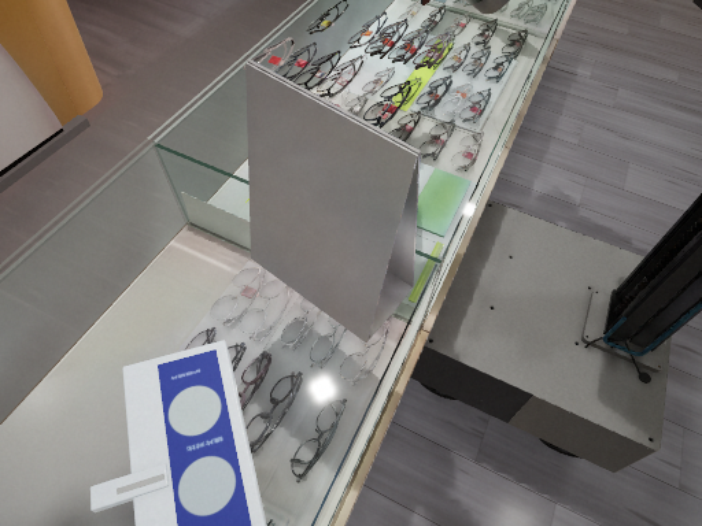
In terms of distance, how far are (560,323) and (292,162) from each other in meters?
0.971

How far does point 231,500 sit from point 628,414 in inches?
39.04

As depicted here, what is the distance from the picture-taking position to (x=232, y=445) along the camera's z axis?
0.503 m

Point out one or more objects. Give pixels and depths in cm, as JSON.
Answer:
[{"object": "display placard", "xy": [358, 189], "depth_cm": 48.8}, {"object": "grey eyeglass frames", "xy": [409, 41], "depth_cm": 103.7}, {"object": "black frames", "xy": [385, 104], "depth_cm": 88.0}]

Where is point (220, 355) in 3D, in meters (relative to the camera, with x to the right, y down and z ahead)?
(-0.149, 0.106, 0.562)

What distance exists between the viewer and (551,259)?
137.4cm

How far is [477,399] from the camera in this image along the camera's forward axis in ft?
4.146

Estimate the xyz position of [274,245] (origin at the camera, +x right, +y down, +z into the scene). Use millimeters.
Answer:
(-99, -22, 640)

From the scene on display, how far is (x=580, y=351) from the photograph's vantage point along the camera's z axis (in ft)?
3.958

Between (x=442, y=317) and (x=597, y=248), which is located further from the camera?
(x=597, y=248)

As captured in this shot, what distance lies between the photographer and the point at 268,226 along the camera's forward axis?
0.626 m

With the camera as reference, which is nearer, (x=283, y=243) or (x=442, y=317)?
(x=283, y=243)

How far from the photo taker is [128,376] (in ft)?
1.776

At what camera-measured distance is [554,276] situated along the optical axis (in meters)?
1.340

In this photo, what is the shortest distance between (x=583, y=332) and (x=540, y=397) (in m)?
0.224

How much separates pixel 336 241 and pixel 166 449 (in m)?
0.279

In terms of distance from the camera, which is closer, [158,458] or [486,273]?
[158,458]

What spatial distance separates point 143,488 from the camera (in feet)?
1.555
